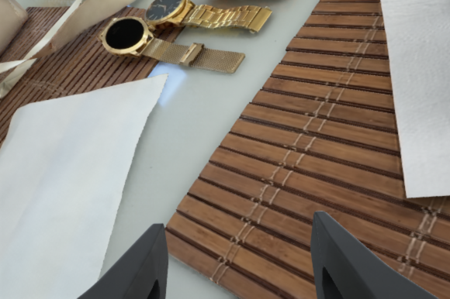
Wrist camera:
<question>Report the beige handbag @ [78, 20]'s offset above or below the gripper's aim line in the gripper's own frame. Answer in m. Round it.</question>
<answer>You'd move 0.04 m down.</answer>
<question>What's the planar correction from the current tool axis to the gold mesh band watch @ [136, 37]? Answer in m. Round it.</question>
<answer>Move 0.09 m to the left and 0.03 m down.</answer>
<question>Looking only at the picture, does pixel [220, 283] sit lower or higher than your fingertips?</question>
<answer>In the picture, pixel [220, 283] appears lower than the fingertips.</answer>
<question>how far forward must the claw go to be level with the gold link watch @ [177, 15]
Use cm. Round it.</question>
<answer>Roughly 29 cm.</answer>
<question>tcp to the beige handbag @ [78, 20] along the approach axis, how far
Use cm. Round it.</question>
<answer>38 cm along the approach axis.</answer>
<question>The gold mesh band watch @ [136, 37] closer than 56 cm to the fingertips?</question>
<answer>yes</answer>
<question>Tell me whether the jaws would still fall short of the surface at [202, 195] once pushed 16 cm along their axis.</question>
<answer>no</answer>
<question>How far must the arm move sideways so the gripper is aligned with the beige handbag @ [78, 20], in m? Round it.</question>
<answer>About 0.17 m to the left.</answer>
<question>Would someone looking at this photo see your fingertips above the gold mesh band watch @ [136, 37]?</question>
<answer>No.</answer>
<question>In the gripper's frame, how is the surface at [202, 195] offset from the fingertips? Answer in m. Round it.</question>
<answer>The TCP reaches the surface at [202, 195] after a tool-frame translation of 0.02 m to the left, 0.07 m down and 0.11 m forward.</answer>
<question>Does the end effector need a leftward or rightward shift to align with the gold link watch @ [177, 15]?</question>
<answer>Easy: left.</answer>
